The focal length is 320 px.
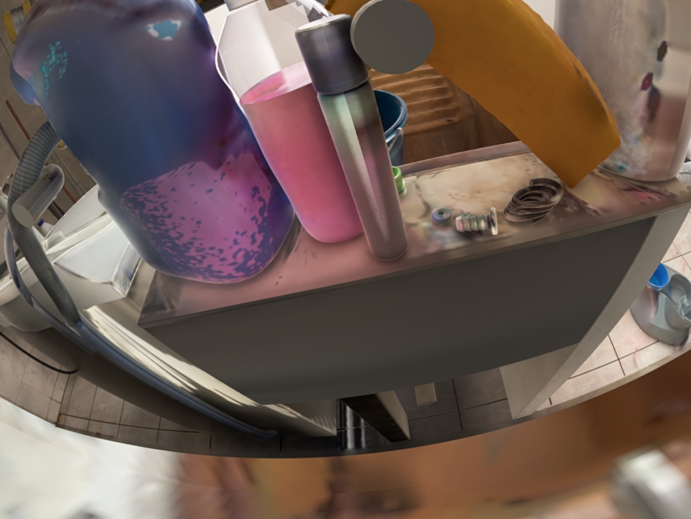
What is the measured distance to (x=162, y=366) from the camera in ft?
1.75

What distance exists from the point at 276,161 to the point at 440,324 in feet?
0.74

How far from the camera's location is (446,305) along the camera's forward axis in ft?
0.97

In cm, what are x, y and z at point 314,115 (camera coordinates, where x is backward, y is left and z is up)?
(-19.9, 2.1, 9.5)

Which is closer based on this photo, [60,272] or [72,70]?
[72,70]

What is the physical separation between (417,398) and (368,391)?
0.18 m

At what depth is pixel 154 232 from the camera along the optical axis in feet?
0.80

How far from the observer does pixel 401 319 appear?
0.31 meters

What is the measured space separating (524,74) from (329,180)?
0.16 meters

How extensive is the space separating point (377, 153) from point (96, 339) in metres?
0.48

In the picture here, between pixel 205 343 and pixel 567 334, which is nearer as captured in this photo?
pixel 205 343

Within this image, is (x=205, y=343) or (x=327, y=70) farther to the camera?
(x=205, y=343)

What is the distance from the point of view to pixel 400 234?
24.5 centimetres

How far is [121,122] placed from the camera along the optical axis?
15.7 centimetres

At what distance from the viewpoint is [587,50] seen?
19.4 centimetres

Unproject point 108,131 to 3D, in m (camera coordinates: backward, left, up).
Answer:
(-0.158, 0.153, 0.083)

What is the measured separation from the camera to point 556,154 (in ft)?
0.74
